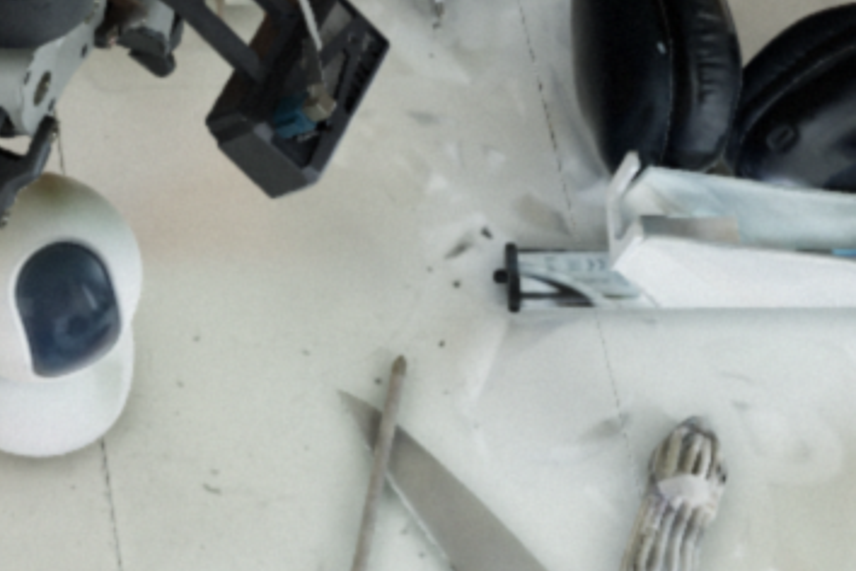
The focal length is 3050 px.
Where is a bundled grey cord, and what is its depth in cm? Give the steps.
Location: (675, 511)
Endpoints: (638, 515), (706, 533)
Span in the image = √((706 - 638)² + (533 - 515)²) = 70 px
Actual span ≈ 2.7 cm
Depth = focal length · actual span / span in the image = 3050 · 2.7 / 70 = 117.6 cm
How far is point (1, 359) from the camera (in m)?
1.16
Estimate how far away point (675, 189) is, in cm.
124.2
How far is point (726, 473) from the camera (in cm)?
121.4
